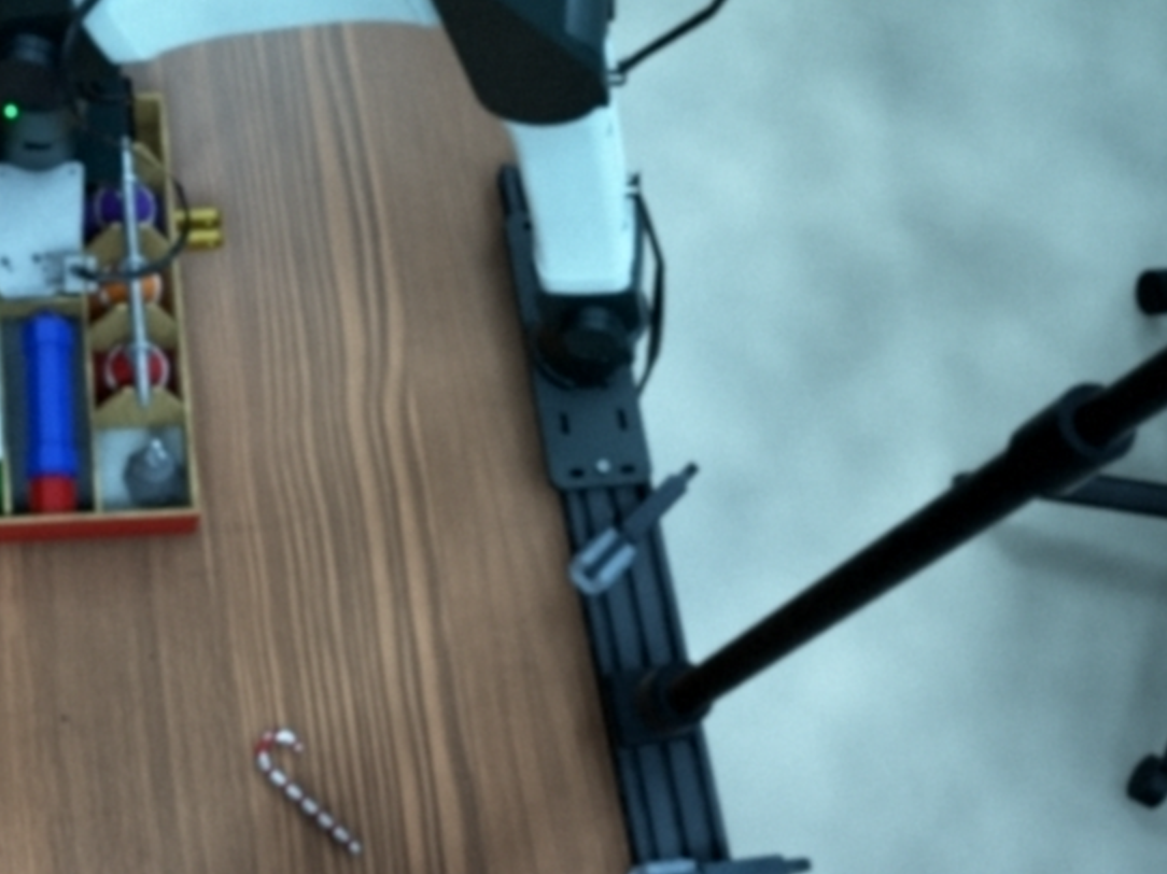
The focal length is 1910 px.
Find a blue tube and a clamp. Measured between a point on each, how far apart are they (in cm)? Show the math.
Blue tube: at (43, 340), depth ≈ 119.8 cm
Clamp: at (596, 577), depth ≈ 122.3 cm
Difference across the image ≈ 38.0 cm
Depth difference = 122.3 - 119.8 = 2.5 cm
Distance = √(difference across the image² + depth difference²) = √(38.0² + 2.5²) = 38.1 cm
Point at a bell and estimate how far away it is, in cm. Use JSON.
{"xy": [154, 465], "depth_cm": 118.0}
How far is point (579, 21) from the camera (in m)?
0.903
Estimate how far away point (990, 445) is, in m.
2.184
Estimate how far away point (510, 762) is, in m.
1.210
